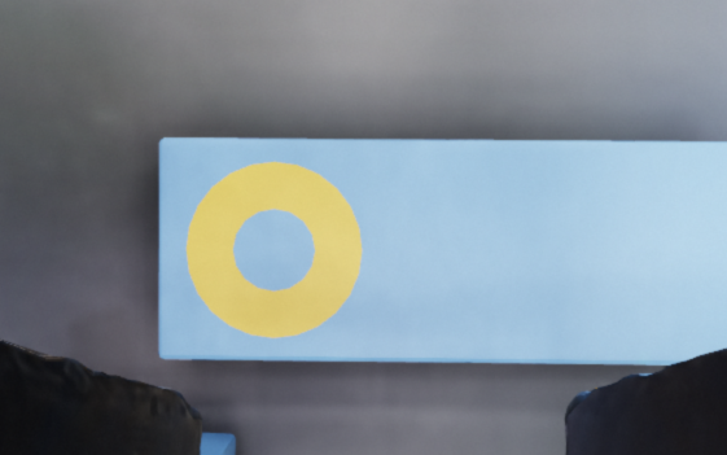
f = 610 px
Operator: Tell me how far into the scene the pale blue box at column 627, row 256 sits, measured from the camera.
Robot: Around 114 mm.
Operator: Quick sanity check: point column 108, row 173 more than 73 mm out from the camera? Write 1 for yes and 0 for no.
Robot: 1
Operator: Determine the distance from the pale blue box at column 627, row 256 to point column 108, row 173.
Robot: approx 107 mm
